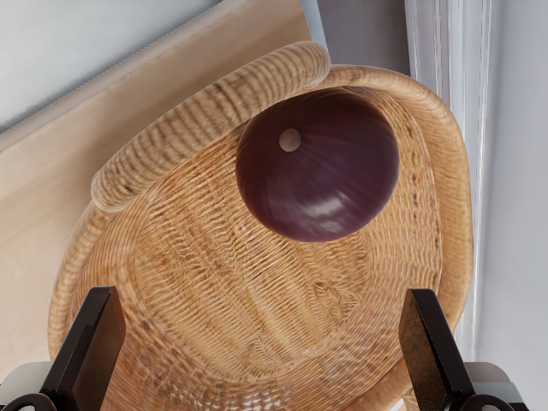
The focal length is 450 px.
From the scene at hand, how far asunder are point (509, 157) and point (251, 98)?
46.7 cm

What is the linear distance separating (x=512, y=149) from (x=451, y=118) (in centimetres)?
30.4

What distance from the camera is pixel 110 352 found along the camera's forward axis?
0.437 ft

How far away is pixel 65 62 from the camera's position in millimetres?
230

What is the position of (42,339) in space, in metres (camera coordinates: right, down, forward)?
(-0.147, 0.085, 0.286)

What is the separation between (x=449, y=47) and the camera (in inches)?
16.56

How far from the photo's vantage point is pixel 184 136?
12.7cm

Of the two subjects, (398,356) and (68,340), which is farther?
(398,356)

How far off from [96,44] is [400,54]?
1.529 ft

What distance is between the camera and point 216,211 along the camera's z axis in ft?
0.945

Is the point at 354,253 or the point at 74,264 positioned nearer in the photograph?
the point at 74,264

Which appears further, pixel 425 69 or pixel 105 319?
pixel 425 69

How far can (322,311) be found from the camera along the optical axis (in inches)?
16.13

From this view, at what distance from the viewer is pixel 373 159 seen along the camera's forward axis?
0.710 feet

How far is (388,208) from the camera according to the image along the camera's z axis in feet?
1.189

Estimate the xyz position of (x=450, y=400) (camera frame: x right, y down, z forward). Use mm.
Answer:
(42, 46, 106)
